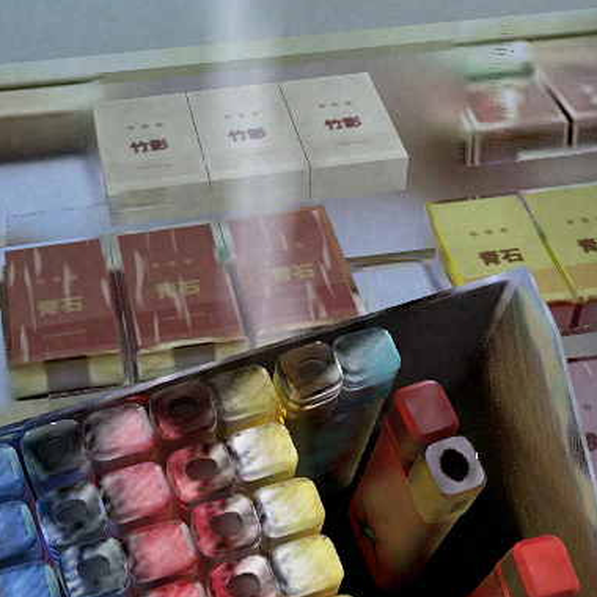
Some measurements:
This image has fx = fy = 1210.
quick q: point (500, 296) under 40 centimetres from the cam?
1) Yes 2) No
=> 1
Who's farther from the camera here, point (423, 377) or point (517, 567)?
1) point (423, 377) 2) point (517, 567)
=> 1
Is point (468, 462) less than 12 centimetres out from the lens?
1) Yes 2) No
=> 2
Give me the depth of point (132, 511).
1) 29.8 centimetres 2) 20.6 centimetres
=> 2
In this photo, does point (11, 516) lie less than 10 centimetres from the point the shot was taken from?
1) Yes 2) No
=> 2
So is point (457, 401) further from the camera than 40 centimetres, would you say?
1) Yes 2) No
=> 2
